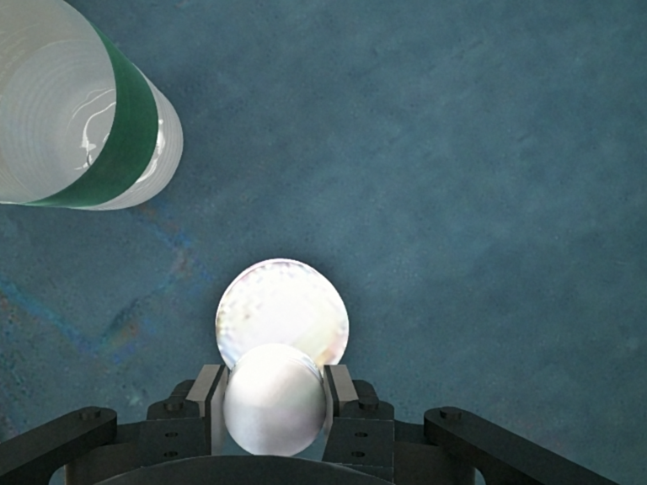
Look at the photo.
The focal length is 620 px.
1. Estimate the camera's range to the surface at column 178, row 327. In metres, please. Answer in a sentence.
The surface at column 178, row 327 appears at a camera distance of 0.306 meters.
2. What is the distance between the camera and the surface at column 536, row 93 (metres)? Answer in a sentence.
From the lens, the surface at column 536, row 93 is about 0.308 meters away.
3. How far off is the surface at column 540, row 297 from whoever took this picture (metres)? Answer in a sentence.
The camera sees the surface at column 540, row 297 at a depth of 0.317 meters.
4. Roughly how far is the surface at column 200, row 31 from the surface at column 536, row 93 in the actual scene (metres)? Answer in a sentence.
A straight line from the surface at column 200, row 31 to the surface at column 536, row 93 would be 0.166 meters long.
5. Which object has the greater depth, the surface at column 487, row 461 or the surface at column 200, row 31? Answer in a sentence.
Of the surface at column 487, row 461 and the surface at column 200, row 31, the one farther from the camera is the surface at column 200, row 31.
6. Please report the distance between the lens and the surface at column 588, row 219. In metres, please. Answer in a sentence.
The surface at column 588, row 219 sits 0.315 meters from the camera.
